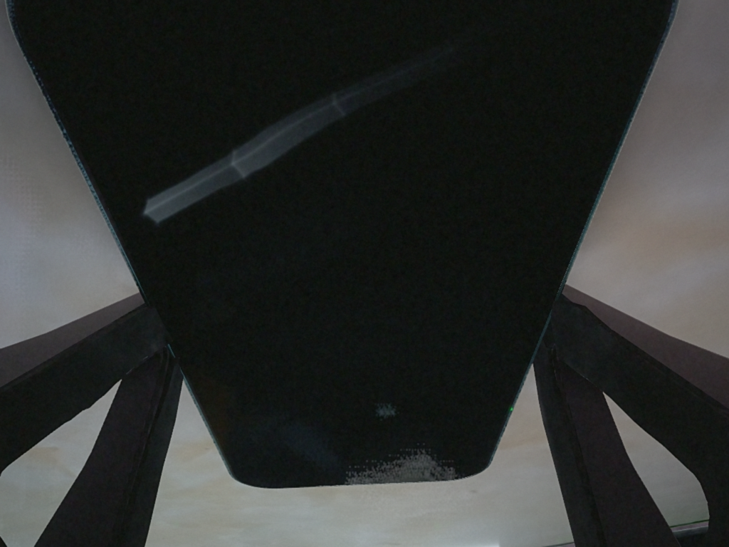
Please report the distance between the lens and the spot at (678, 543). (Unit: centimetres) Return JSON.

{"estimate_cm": 8.8}

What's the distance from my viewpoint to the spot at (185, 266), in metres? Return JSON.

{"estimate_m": 0.090}

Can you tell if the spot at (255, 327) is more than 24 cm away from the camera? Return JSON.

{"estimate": false}

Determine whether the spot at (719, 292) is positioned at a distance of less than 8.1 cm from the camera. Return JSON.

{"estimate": false}

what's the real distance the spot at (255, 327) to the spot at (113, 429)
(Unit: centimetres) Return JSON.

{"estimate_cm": 3.0}

